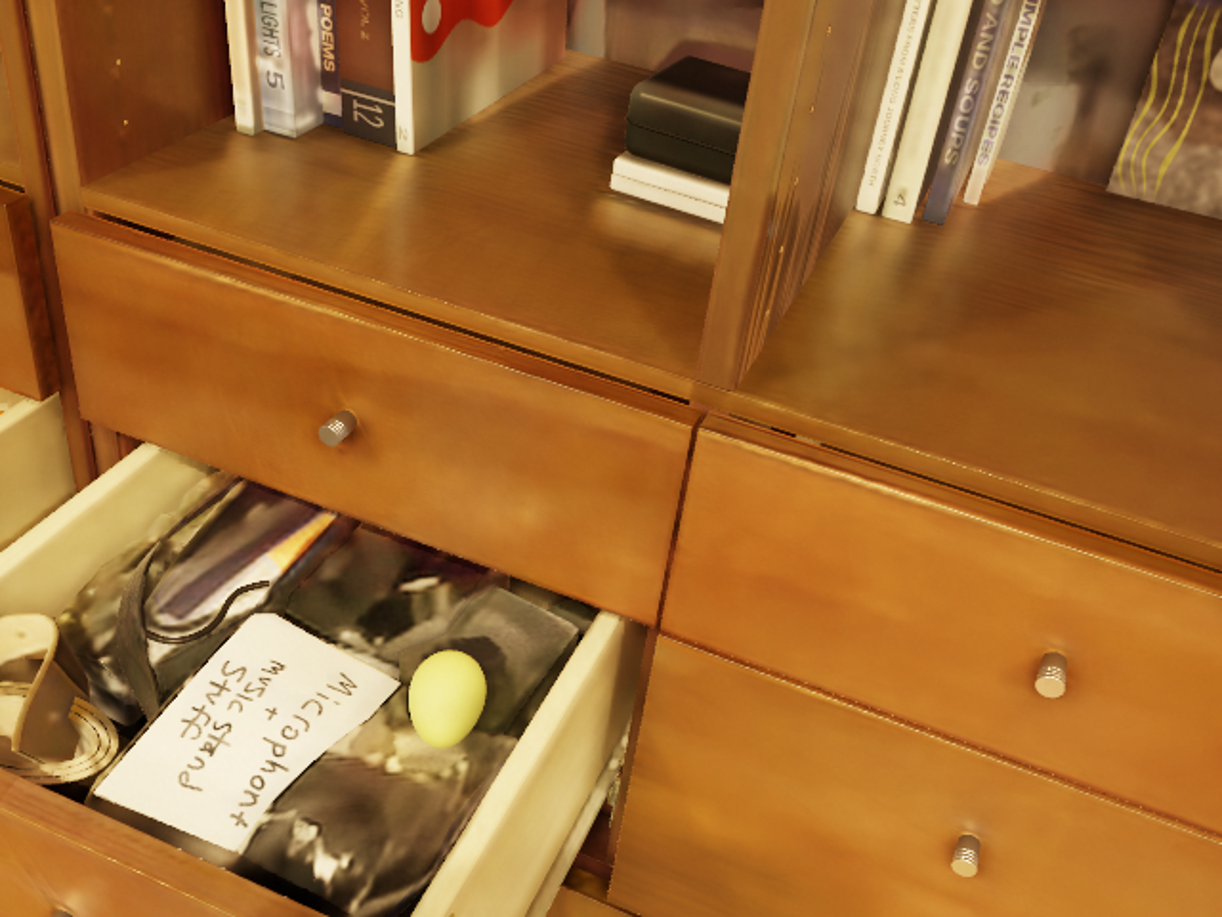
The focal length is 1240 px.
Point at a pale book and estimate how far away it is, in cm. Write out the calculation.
Location: (289, 81)
Edges: (259, 69), (320, 65)
Span in pixels = √((320 − 259)² + (69 − 65)²) = 61 px
True span ≈ 3.5 cm
Depth = focal length × true span / span in pixels = 1240 × 3.5 / 61 = 71.1 cm
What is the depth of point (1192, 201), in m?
0.78
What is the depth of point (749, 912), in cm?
70.4
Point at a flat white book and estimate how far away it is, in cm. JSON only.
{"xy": [690, 188], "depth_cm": 68.7}
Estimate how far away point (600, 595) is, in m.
0.62
